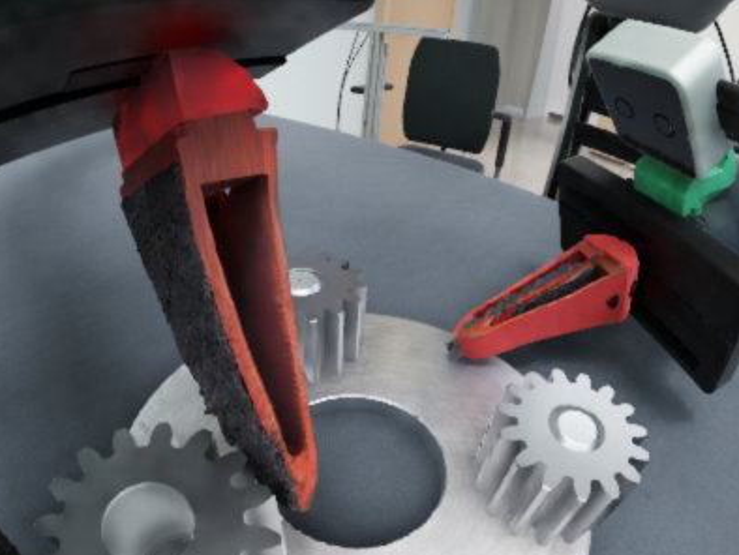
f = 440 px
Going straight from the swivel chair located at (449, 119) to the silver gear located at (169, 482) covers 180.2 cm.
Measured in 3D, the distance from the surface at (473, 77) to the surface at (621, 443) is 176.4 cm.
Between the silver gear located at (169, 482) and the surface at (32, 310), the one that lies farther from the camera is the surface at (32, 310).
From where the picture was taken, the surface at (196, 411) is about 12.2 cm away.
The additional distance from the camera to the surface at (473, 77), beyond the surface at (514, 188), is 126.6 cm.
